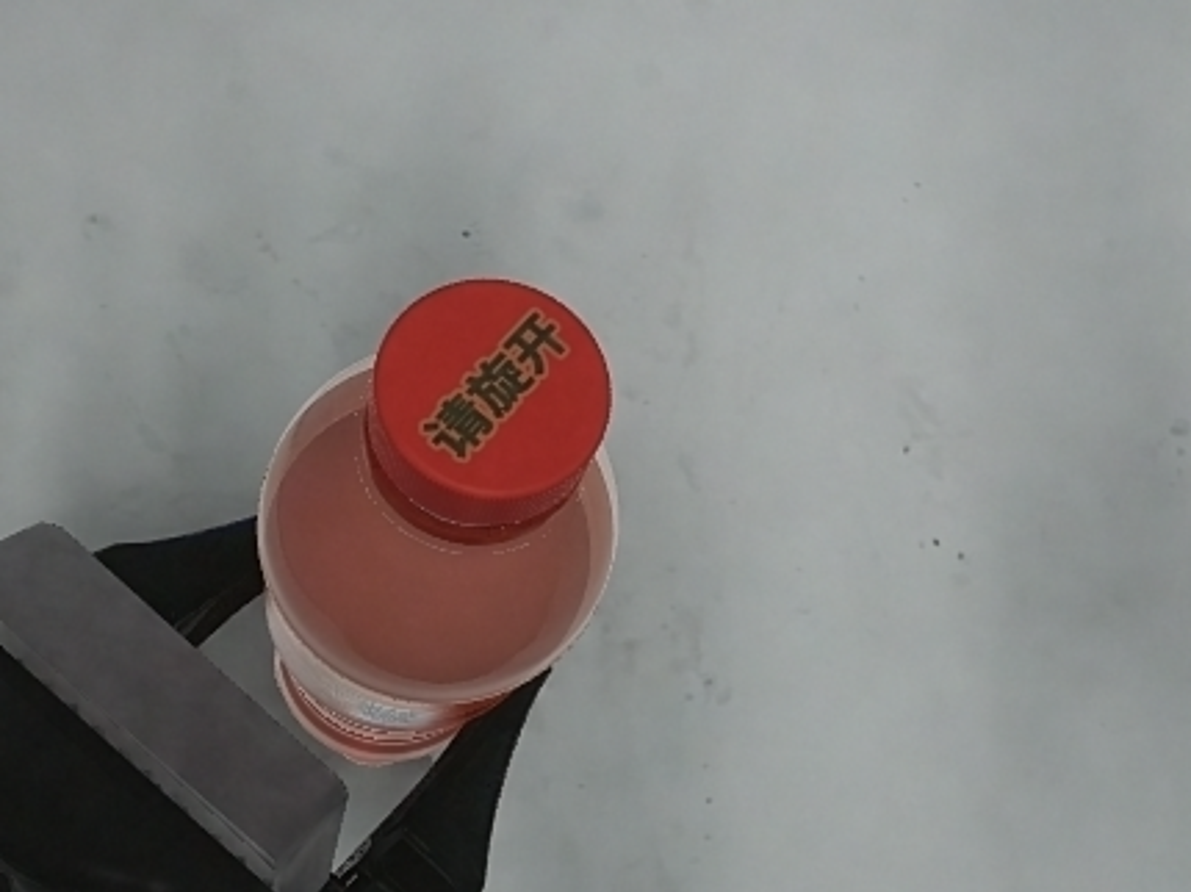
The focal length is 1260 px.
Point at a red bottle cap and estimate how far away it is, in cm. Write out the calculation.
Position in the image: (466, 355)
Opposite edges: (490, 280), (490, 525)
Apparent span = 525 - 280 = 245 px
Actual span: about 3.1 cm
Depth = focal length * actual span / apparent span = 1260 * 3.1 / 245 = 15.9 cm
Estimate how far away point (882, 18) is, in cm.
52.1
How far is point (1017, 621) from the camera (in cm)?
45.3
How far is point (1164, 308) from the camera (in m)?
0.506
